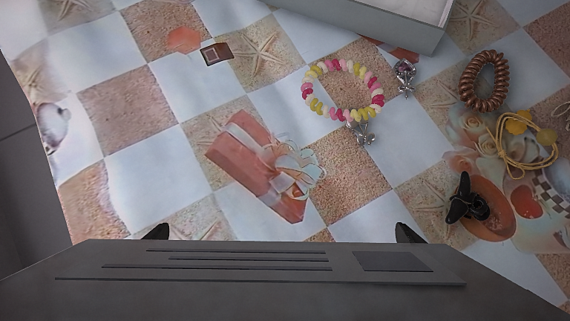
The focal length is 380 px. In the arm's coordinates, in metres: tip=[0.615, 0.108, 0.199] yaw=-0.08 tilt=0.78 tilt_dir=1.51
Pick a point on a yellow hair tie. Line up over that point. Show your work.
Yellow hair tie: pixel (514, 122)
Going straight down, the gripper lands at: (287, 243)
Offset right in the picture: about 0.195 m
Offset up in the picture: about 0.100 m
Picture right, in the arm's axes = (cos(yaw), sin(yaw)) = (cos(-0.08), sin(-0.08)) = (0.997, -0.080)
Picture up, in the arm's axes = (-sin(yaw), cos(yaw)) = (0.080, 0.997)
Move = offset right * picture right + offset up * picture up = 0.195 * (0.997, -0.080) + 0.100 * (0.080, 0.997) = (0.202, 0.084) m
Target = tip + move = (0.615, 0.108) + (0.202, 0.084) = (0.817, 0.192) m
Length of the move = sqrt(0.202^2 + 0.084^2) = 0.219 m
Lined up before the move (within 0.02 m)? 0.219 >= 0.02, so no
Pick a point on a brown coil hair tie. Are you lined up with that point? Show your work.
Brown coil hair tie: pixel (484, 56)
Going straight down, the gripper lands at: (287, 243)
Offset right in the picture: about 0.175 m
Offset up in the picture: about 0.159 m
Picture right, in the arm's axes = (cos(yaw), sin(yaw)) = (cos(-0.08), sin(-0.08)) = (0.997, -0.080)
Picture up, in the arm's axes = (-sin(yaw), cos(yaw)) = (0.080, 0.997)
Move = offset right * picture right + offset up * picture up = 0.175 * (0.997, -0.080) + 0.159 * (0.080, 0.997) = (0.187, 0.145) m
Target = tip + move = (0.615, 0.108) + (0.187, 0.145) = (0.802, 0.253) m
Length of the move = sqrt(0.187^2 + 0.145^2) = 0.237 m
Lined up (within 0.02 m)? 0.237 >= 0.02, so no
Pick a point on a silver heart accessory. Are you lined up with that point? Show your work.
Silver heart accessory: pixel (412, 71)
Going straight down, the gripper lands at: (287, 243)
Offset right in the picture: about 0.112 m
Offset up in the picture: about 0.149 m
Picture right, in the arm's axes = (cos(yaw), sin(yaw)) = (cos(-0.08), sin(-0.08)) = (0.997, -0.080)
Picture up, in the arm's axes = (-sin(yaw), cos(yaw)) = (0.080, 0.997)
Move = offset right * picture right + offset up * picture up = 0.112 * (0.997, -0.080) + 0.149 * (0.080, 0.997) = (0.124, 0.140) m
Target = tip + move = (0.615, 0.108) + (0.124, 0.140) = (0.739, 0.248) m
Length of the move = sqrt(0.124^2 + 0.140^2) = 0.187 m
Lined up (within 0.02 m)? 0.187 >= 0.02, so no
